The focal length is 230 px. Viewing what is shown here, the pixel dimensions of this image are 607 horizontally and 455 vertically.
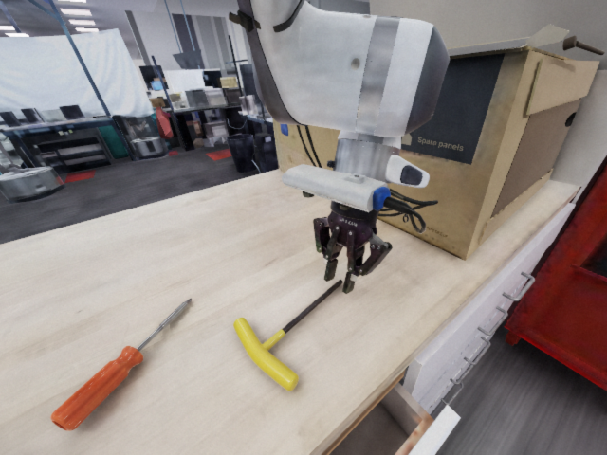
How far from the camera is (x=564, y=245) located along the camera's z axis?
74.1 centimetres

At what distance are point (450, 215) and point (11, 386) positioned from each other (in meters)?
0.708

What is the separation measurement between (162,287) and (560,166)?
111.5cm

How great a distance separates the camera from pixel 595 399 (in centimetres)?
87.3

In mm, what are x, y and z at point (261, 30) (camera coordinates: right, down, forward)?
(-30, -144, 170)

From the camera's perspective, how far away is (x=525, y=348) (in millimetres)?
1066

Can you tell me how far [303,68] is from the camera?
19.5 centimetres

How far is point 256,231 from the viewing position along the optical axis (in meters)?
0.592

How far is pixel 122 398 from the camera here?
0.981 feet

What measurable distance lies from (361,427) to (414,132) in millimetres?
516

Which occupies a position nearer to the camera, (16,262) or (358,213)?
(358,213)

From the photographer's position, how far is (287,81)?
8.00 inches

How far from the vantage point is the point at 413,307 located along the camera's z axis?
1.176 feet

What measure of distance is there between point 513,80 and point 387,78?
0.245 metres

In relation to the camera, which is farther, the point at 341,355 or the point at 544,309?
the point at 544,309

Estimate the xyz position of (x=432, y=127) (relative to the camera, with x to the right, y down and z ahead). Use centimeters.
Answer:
(22.9, -17.7, 39.1)
